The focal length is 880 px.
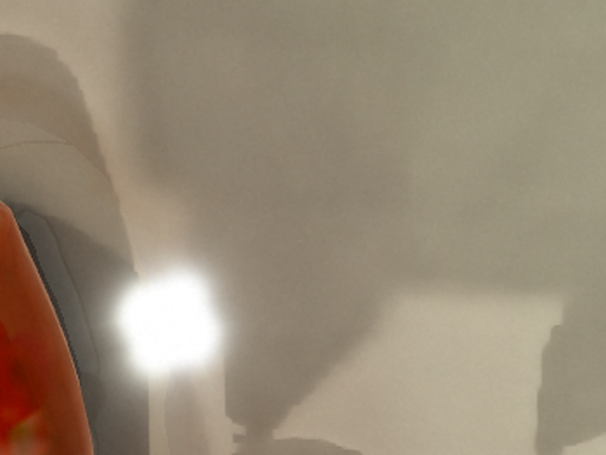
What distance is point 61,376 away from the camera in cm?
9.4

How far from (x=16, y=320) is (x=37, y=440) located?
0.51 inches

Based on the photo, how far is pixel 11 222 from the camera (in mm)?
91

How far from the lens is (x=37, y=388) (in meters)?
0.090

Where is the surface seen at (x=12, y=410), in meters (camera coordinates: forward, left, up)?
(0.088, 0.028, -0.018)

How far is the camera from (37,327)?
9.0 centimetres

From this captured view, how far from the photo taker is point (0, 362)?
86 millimetres

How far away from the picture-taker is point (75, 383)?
0.321 ft

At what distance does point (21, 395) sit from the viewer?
0.088m

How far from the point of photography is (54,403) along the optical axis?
9.2 centimetres

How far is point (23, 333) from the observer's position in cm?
8.8

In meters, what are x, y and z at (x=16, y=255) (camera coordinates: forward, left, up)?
(0.089, 0.029, -0.003)

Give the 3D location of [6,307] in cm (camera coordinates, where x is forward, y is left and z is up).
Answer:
(8.6, 2.9, -0.8)

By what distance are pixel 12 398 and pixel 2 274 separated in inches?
0.49
